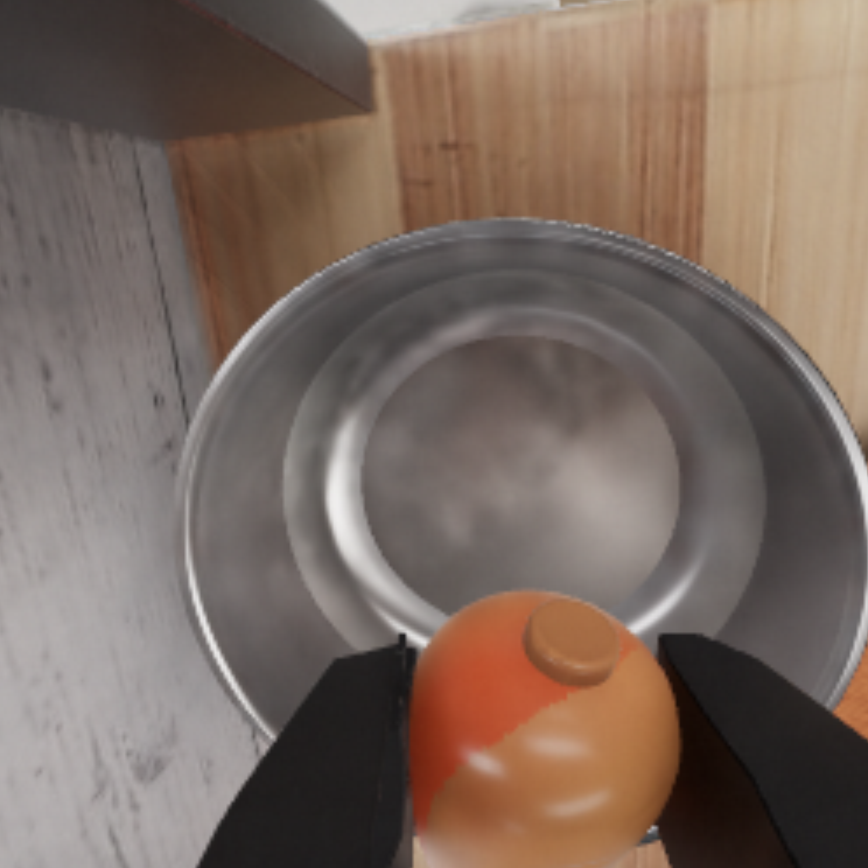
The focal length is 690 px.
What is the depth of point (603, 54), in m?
0.130
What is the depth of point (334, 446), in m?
0.163
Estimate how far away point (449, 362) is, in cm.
15.4
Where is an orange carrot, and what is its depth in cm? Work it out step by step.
Location: (491, 708)
Edge pixels: (410, 752), (678, 752)
Apparent span = 678 - 410 = 268 px
Real span ≈ 2.9 cm
Distance from the camera = focal length × real span / apparent span = 690 × 2.9 / 268 = 7.5 cm
